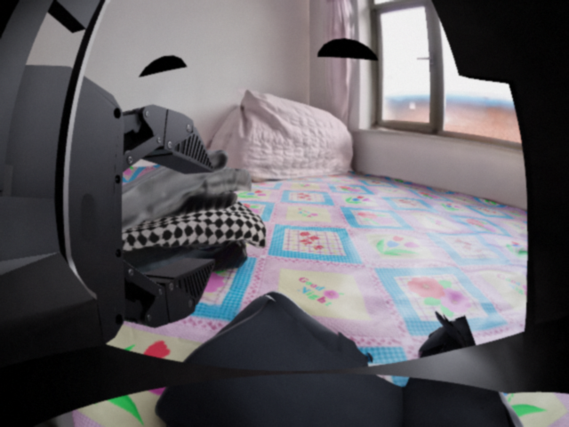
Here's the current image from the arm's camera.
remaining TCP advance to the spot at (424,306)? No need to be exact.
8 inches.
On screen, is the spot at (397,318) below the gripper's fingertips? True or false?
True.
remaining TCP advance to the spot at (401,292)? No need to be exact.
10 inches.
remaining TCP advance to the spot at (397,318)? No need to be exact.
7 inches.
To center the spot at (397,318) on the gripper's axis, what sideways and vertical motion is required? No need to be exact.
9 inches right, 6 inches down.
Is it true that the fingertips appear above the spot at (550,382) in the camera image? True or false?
True.
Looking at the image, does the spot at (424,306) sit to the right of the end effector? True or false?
True.
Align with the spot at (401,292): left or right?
Right.
